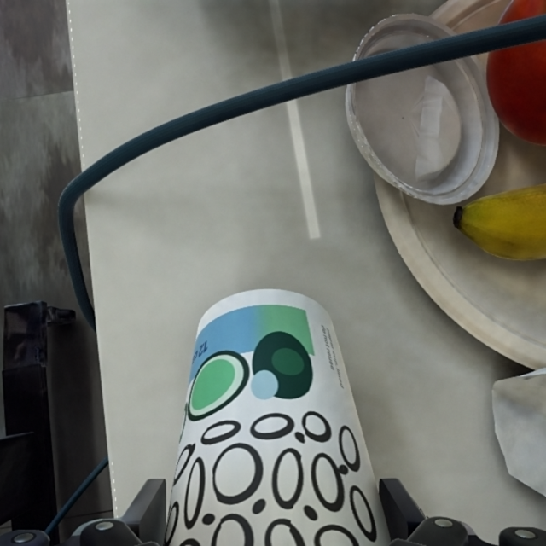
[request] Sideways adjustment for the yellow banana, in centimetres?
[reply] right: 10.7 cm
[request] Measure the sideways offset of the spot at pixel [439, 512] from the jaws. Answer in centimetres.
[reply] right: 7.9 cm
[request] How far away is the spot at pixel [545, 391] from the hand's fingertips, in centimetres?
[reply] approximately 14.3 cm
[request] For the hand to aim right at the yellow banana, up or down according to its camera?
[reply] up
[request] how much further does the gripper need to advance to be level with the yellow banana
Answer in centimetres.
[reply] approximately 5.9 cm
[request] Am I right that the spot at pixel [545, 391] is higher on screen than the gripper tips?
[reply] yes
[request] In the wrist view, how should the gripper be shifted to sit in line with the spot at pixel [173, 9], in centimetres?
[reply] left: 5.7 cm, up: 23.4 cm
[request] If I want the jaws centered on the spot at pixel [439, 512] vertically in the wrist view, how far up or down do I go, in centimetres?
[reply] down: 3.1 cm
